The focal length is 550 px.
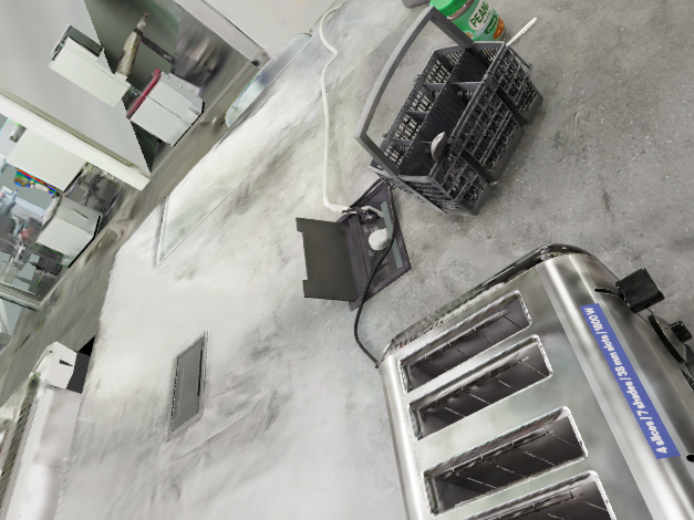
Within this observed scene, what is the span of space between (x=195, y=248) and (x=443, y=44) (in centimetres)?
86.3

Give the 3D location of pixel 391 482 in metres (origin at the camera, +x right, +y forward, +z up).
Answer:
(0.058, 0.718, -0.293)

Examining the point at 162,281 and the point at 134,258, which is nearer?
the point at 162,281

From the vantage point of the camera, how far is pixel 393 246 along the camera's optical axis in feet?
3.09

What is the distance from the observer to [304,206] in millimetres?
1207

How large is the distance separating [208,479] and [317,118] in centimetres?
84.9

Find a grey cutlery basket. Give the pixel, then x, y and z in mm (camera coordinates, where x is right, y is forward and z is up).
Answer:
(498, 103), at (212, 783, 219)

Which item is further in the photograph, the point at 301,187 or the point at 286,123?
the point at 286,123

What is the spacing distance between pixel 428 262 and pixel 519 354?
394 mm

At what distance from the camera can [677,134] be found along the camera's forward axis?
651 millimetres

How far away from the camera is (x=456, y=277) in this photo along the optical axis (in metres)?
0.80

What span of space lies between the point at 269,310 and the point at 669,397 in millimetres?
832

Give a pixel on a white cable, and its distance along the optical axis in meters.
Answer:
(328,45), 1.456 meters

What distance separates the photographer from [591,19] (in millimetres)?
835

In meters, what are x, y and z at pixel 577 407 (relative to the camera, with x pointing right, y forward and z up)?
(0.166, 0.398, -0.107)

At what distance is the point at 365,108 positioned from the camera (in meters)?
0.76

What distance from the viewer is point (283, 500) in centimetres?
84.6

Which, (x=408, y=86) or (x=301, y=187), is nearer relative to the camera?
(x=408, y=86)

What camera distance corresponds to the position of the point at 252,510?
887 millimetres
